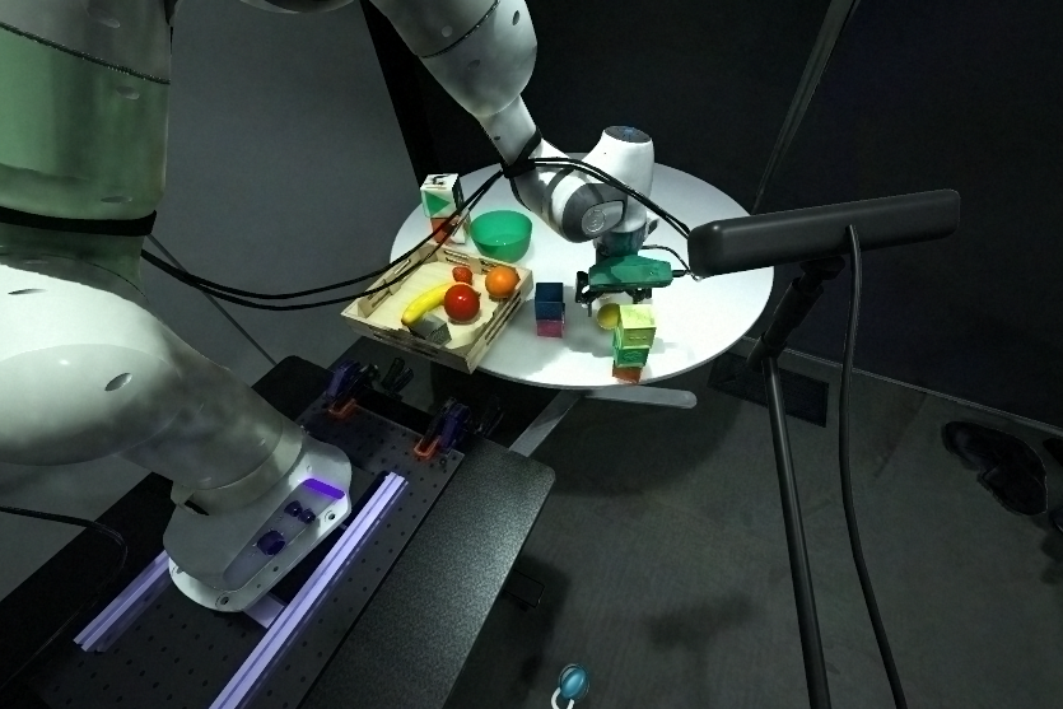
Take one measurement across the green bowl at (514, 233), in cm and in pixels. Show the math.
True span: about 15.9 cm
Opposite edges: (469, 225), (529, 242)
Apparent span = sqrt((529 - 469)^2 + (242 - 225)^2) = 62 px
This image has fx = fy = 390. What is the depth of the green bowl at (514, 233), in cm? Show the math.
Distance = focal length * true span / apparent span = 390 * 15.9 / 62 = 100.0 cm
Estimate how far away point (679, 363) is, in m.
0.779
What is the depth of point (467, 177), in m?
1.255
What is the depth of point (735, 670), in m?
1.061
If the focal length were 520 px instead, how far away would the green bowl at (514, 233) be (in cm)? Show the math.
Distance = focal length * true span / apparent span = 520 * 15.9 / 62 = 133.4 cm
